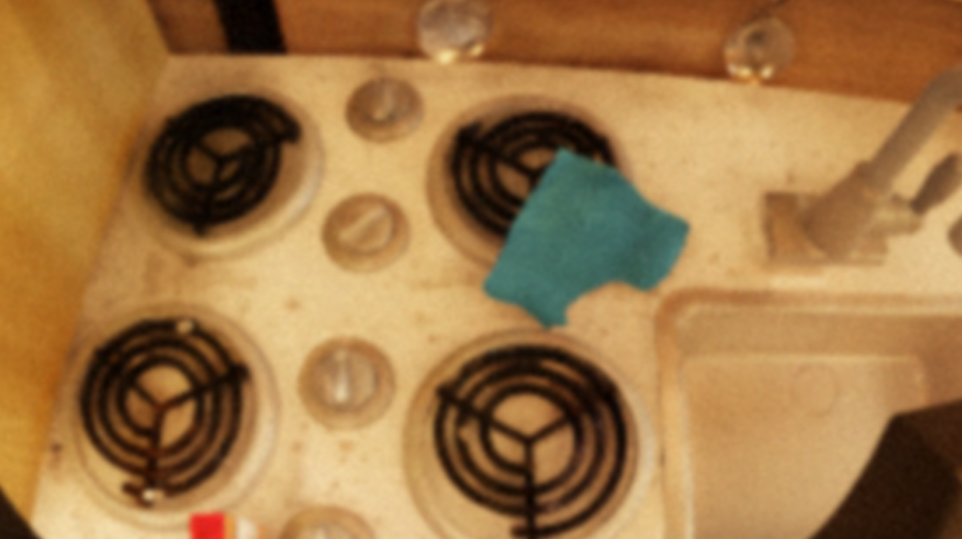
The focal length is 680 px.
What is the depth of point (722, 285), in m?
0.401
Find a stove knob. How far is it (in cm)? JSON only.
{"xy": [351, 372], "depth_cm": 35.5}
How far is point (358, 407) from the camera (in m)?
0.351
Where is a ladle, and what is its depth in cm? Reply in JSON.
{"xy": [771, 47], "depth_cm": 43.9}
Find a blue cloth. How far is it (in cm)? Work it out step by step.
Location: (564, 218)
Endpoints: (543, 328), (630, 182)
Size in pixels = sqrt((630 - 543)^2 + (328 - 182)^2) = 170 px
True size ≈ 10.1 cm
Distance from the camera = focal length * true size / size in pixels = 680 * 10.1 / 170 = 40.4 cm
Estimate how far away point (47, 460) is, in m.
0.329
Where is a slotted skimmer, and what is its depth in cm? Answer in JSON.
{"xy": [477, 29], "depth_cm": 44.6}
